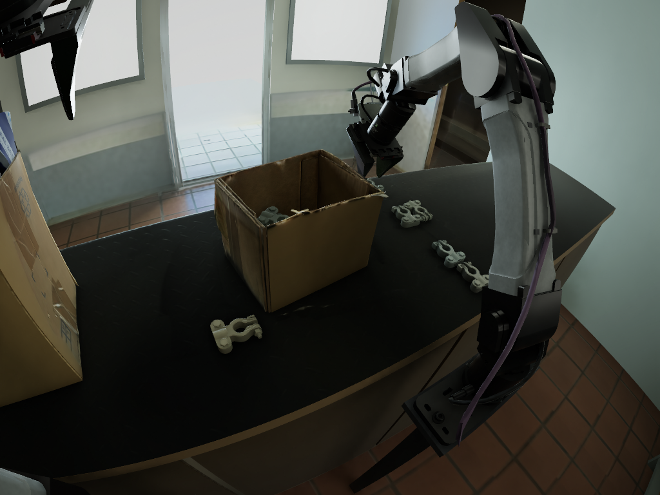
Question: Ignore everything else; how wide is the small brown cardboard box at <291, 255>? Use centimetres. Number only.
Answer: 24.8

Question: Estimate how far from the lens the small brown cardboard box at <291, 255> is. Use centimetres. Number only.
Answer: 38.6

